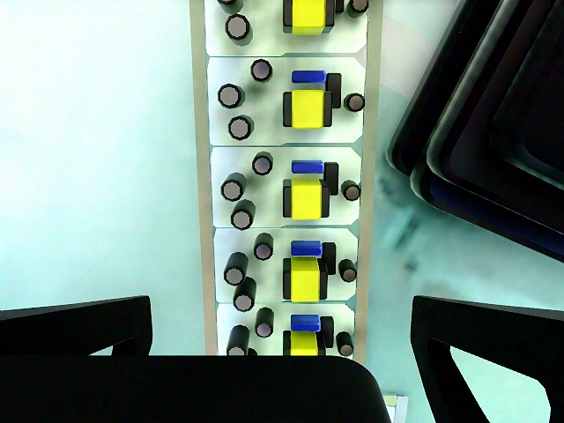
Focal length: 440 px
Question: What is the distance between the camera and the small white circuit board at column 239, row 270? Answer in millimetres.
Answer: 154 mm

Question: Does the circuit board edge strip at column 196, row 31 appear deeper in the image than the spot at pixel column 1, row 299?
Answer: No

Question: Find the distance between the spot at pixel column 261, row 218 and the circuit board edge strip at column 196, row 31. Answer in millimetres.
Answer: 68 mm

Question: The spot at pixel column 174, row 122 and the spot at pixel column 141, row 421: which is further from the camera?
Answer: The spot at pixel column 174, row 122

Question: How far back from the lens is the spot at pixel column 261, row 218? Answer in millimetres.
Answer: 164 mm

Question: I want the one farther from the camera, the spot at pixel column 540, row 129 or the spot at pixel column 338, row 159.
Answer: The spot at pixel column 338, row 159

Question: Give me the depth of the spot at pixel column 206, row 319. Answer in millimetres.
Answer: 175 mm

